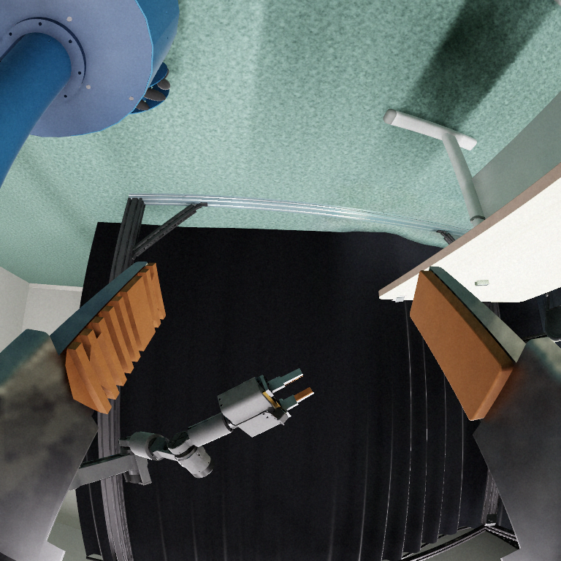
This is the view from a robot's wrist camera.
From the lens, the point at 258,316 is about 5.1 ft away.
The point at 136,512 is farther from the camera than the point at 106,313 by 3.4 ft.
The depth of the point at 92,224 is 5.2 ft.
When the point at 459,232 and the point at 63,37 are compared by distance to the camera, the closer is the point at 63,37.
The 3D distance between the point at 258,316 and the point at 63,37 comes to 4.7 ft.
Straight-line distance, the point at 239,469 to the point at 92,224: 5.6 ft.
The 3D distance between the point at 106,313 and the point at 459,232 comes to 6.6 ft.
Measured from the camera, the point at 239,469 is 4.2 ft away.
